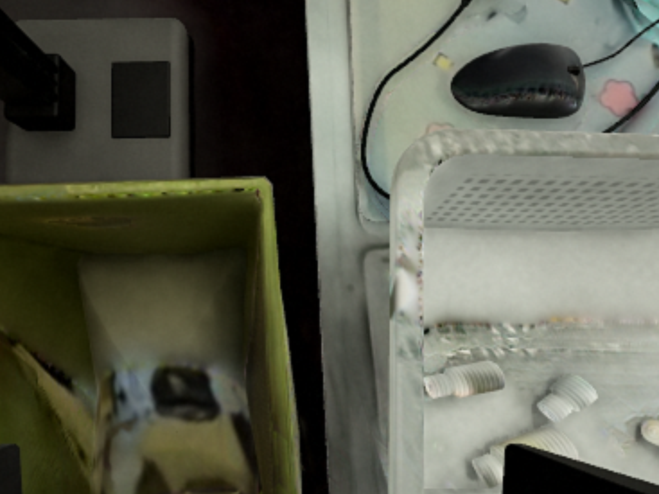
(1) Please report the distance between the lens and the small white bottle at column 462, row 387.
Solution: 319 mm
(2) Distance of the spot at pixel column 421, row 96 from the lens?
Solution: 352 mm
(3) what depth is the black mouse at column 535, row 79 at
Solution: 340 mm
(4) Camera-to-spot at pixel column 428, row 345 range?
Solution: 340 mm
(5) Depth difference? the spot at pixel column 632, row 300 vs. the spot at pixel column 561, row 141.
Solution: 133 mm
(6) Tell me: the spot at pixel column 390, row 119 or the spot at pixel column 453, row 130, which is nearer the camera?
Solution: the spot at pixel column 453, row 130
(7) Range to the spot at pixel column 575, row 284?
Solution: 376 mm
